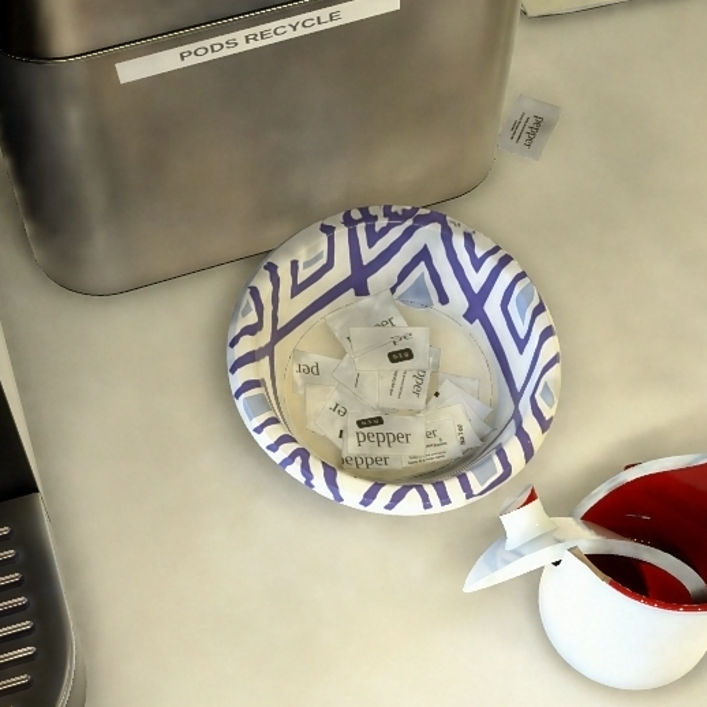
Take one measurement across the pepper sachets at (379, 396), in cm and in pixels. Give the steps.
Physical size ≈ 7.9 cm
Edges: (305, 412), (469, 378)
Size in the image = sqrt((469 - 305)^2 + (412 - 378)^2) = 167 px
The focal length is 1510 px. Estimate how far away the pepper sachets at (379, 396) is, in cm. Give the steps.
Depth = focal length * physical size / size in the image = 1510 * 7.9 / 167 = 71.4 cm
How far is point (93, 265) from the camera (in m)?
0.70
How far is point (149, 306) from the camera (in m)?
0.72
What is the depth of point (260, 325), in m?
0.68
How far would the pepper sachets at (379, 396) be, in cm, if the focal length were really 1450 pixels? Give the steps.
Depth = focal length * physical size / size in the image = 1450 * 7.9 / 167 = 68.6 cm
